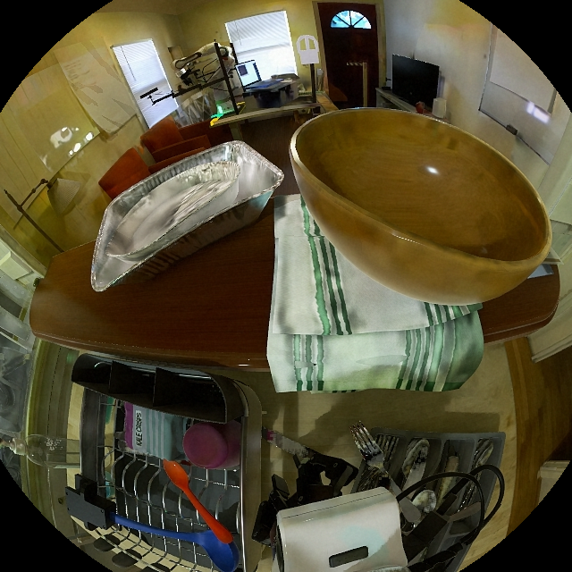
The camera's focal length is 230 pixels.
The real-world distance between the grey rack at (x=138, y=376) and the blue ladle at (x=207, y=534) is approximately 28.3 centimeters.
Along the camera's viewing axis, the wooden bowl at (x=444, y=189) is 26.2 centimeters out.
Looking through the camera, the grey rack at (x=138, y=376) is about 30.2 centimeters away.
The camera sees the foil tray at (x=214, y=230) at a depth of 28.9 centimeters.
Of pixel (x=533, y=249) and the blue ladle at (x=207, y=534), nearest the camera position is pixel (x=533, y=249).
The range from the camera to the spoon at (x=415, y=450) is 23.9 centimeters.
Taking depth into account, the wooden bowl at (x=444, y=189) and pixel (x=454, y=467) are 43.6 centimeters apart.
